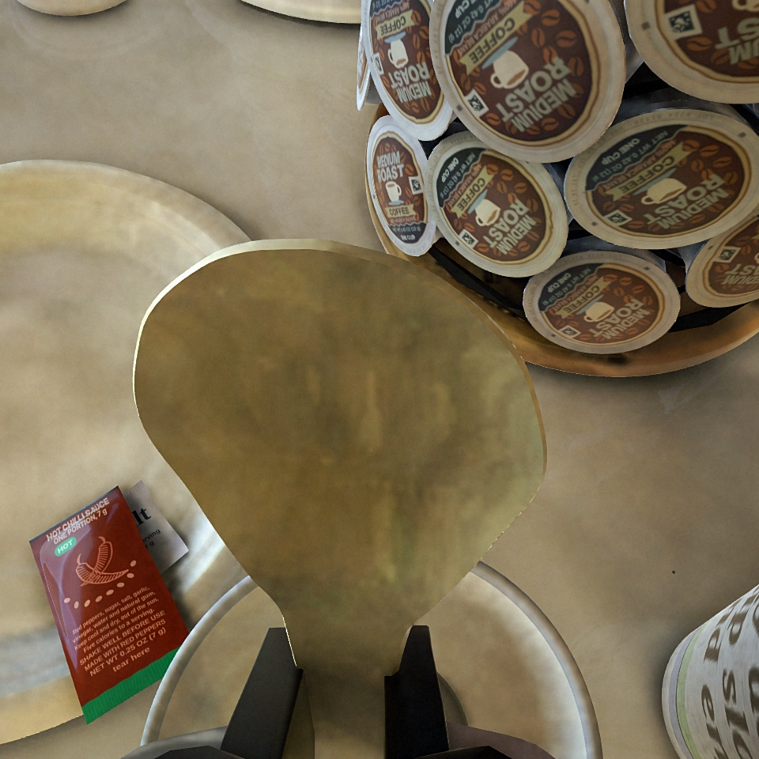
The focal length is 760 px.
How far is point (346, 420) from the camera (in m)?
0.075
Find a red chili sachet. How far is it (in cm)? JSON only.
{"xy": [124, 636], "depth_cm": 23.8}
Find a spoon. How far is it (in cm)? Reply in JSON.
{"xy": [433, 432], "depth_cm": 7.2}
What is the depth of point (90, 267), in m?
0.321
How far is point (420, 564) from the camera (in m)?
0.081
